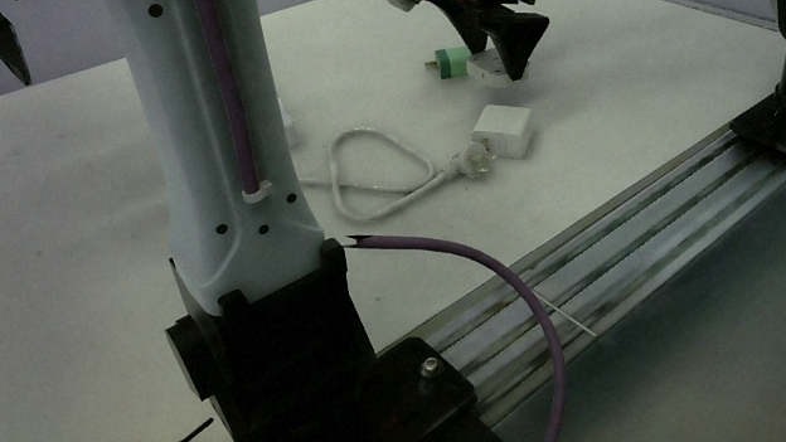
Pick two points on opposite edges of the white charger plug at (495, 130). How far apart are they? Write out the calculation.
True size ≈ 6.4 cm
Edges: (473, 128), (531, 135)
Size in the image = √((531 - 473)² + (135 - 128)²) = 58 px
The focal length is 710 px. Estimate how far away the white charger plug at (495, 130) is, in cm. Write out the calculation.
Depth = focal length × true size / size in the image = 710 × 6.4 / 58 = 78.3 cm
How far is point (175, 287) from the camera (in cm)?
58.7
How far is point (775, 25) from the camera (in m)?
1.03
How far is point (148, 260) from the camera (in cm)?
61.9
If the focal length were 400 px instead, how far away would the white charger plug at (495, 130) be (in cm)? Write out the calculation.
Depth = focal length × true size / size in the image = 400 × 6.4 / 58 = 44.1 cm
